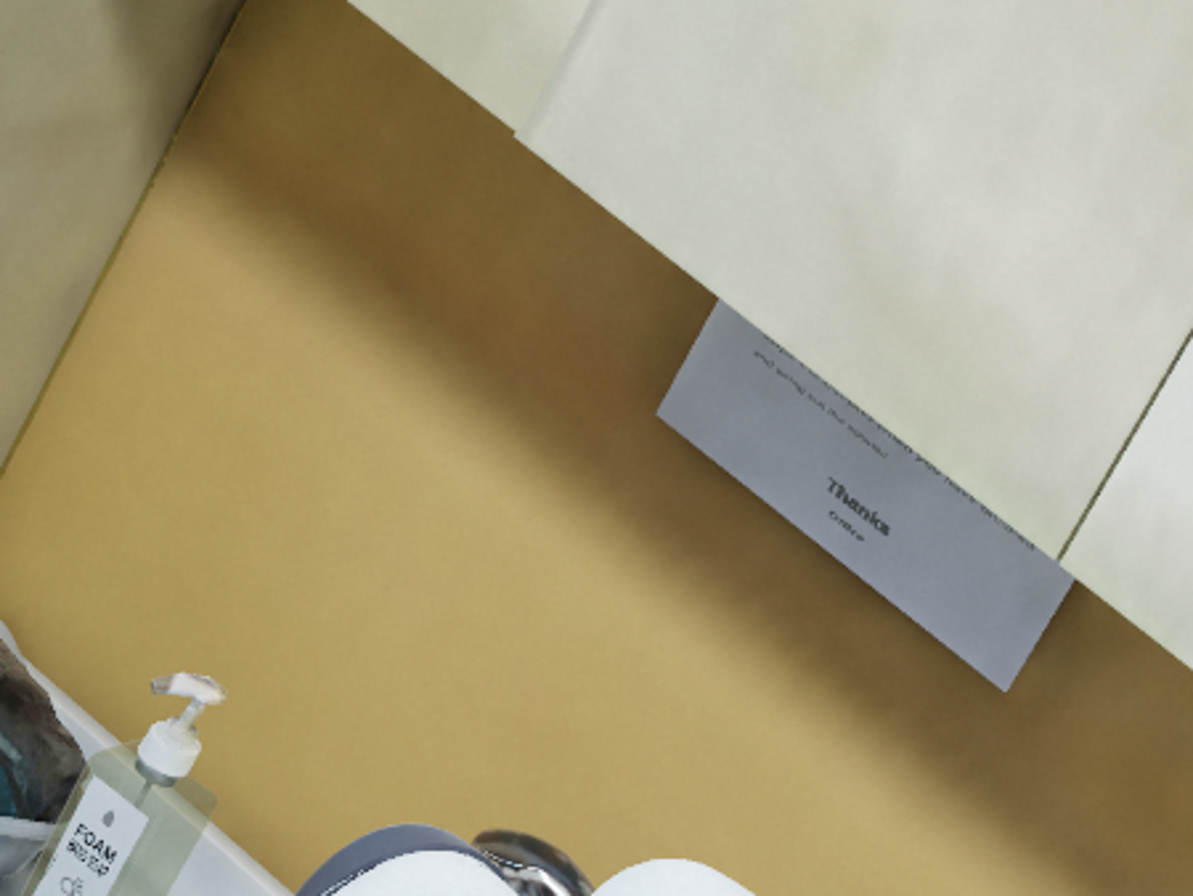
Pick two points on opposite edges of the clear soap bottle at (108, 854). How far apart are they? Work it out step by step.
True size ≈ 8.7 cm
Opposite edges: (56, 825), (169, 889)
Apparent size = √((169 − 56)² + (889 − 825)²) = 130 px
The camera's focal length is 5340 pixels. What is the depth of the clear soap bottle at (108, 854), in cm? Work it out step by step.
Depth = focal length × true size ÷ apparent size = 5340 × 8.7 ÷ 130 = 357.4 cm
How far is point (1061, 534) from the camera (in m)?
2.832
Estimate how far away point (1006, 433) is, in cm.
284.8
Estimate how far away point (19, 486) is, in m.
3.592
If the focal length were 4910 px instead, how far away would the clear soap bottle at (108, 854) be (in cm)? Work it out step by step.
Depth = focal length × true size ÷ apparent size = 4910 × 8.7 ÷ 130 = 328.6 cm
